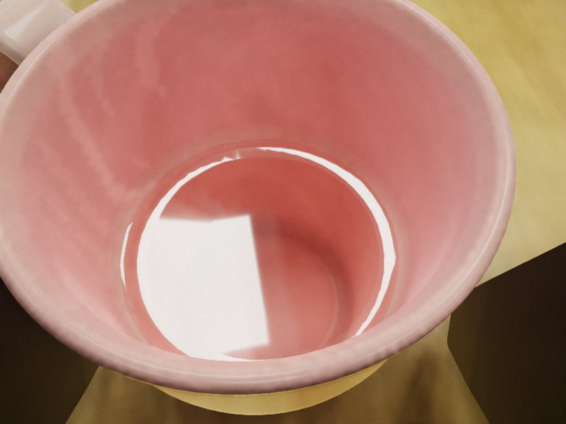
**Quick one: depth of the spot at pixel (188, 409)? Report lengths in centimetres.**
About 10.4 cm.

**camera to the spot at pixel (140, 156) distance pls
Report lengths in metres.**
0.089 m from the camera.

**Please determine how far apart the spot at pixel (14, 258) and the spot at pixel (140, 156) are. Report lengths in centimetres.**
I get 4.3 cm.

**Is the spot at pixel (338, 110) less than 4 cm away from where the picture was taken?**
No

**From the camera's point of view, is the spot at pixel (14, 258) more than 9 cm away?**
No

